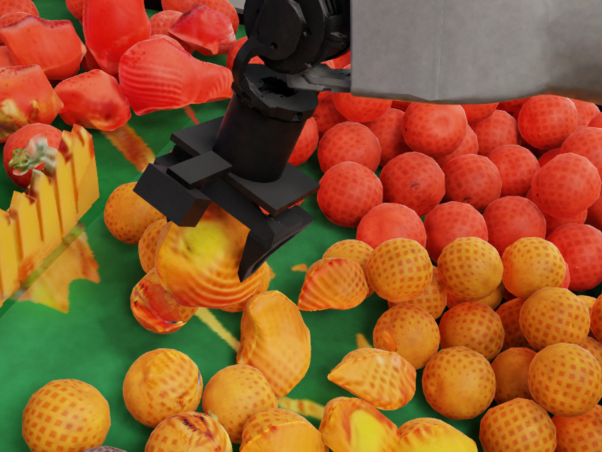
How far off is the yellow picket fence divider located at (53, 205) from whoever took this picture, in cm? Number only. 77.6
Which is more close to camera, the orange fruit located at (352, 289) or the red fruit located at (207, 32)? orange fruit
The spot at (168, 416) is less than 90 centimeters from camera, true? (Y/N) Y
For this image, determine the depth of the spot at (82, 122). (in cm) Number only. 95.9
